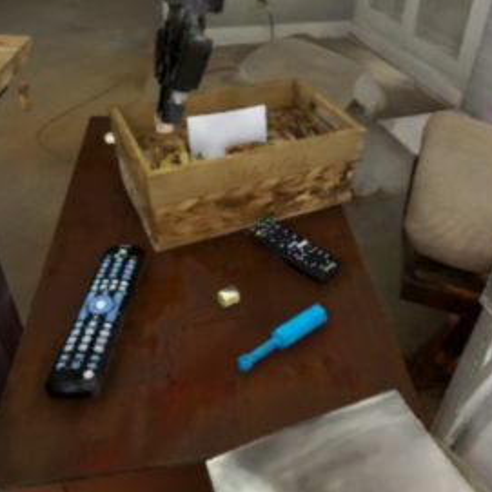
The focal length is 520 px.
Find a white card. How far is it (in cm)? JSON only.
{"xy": [238, 131], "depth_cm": 81.9}
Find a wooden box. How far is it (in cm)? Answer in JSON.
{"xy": [180, 193], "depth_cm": 61.6}
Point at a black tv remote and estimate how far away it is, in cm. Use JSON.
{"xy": [113, 275], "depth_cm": 57.8}
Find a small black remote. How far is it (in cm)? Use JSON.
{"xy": [273, 233], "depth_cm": 67.4}
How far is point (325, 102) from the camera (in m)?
0.77
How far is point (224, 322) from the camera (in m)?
0.57
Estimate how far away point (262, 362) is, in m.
0.54
